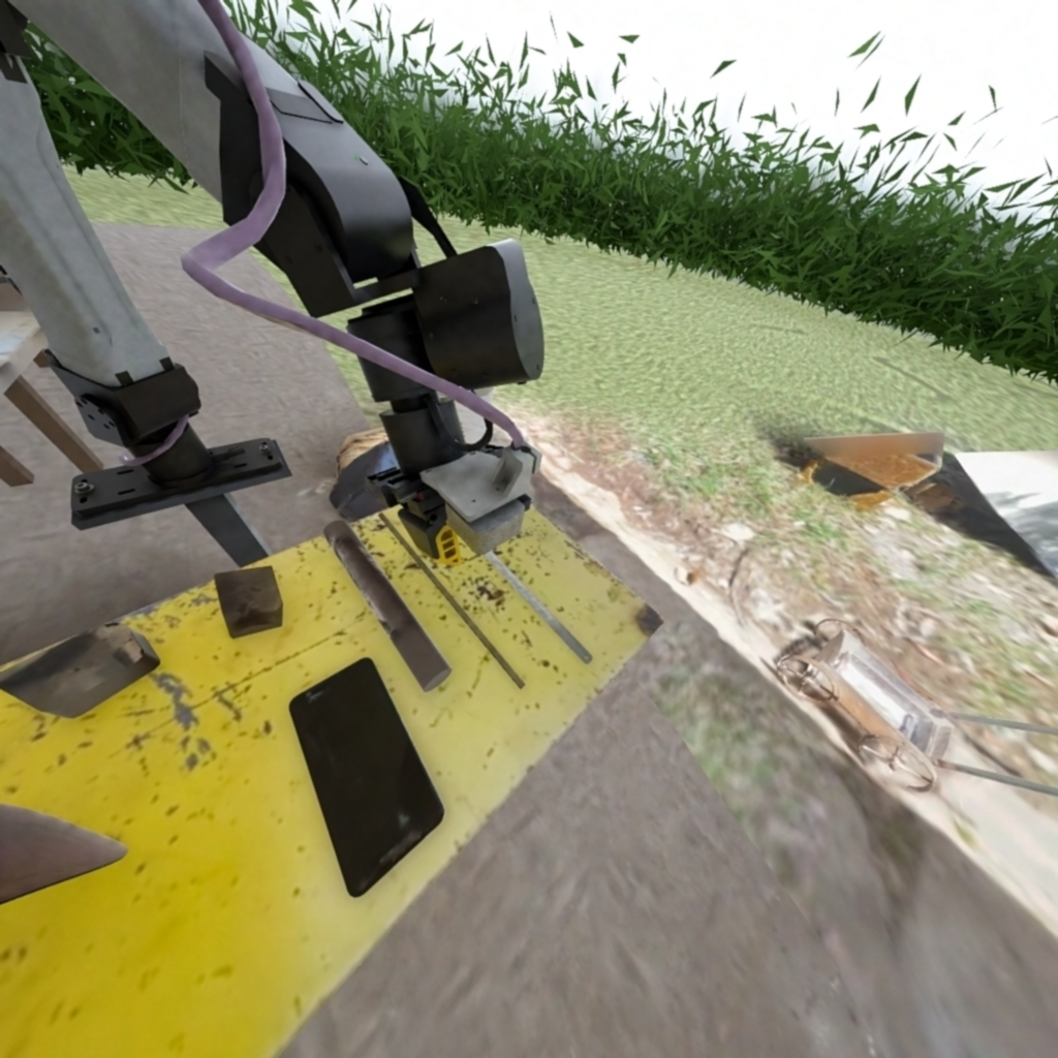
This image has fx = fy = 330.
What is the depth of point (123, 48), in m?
0.140
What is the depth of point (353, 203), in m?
0.163
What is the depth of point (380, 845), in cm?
23.1
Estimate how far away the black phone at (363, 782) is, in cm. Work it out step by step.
Actual size ≈ 14.8 cm
Edge pixels: (316, 685), (401, 859)
Apparent size = √((401 - 316)² + (859 - 685)²) = 194 px
Distance from the camera = focal length × actual size / apparent size = 330 × 14.8 / 194 = 25.2 cm
